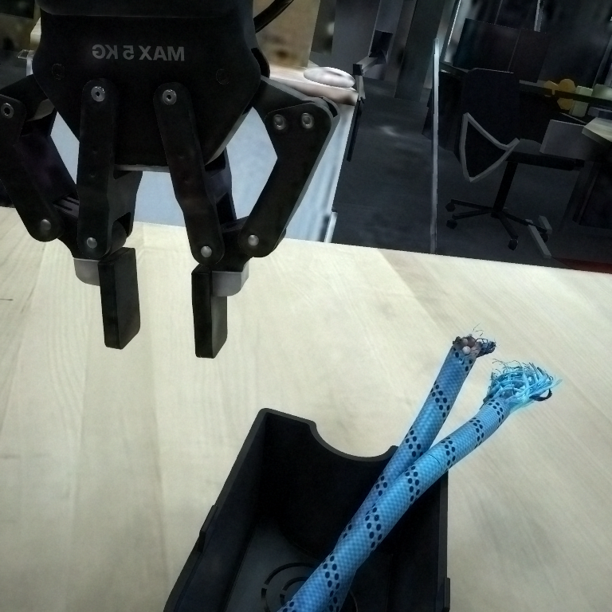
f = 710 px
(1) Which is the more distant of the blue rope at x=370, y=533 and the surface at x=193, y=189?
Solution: The blue rope at x=370, y=533.
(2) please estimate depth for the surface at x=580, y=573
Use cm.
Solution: 37.9 cm.
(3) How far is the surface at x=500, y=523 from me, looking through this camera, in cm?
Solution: 40.3 cm.
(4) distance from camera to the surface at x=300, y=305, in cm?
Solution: 61.1 cm.
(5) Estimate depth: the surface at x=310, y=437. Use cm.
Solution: 34.2 cm.
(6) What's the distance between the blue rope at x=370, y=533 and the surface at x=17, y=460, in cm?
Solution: 19.2 cm.
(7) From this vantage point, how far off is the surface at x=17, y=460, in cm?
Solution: 37.0 cm.
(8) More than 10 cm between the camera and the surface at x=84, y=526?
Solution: Yes.
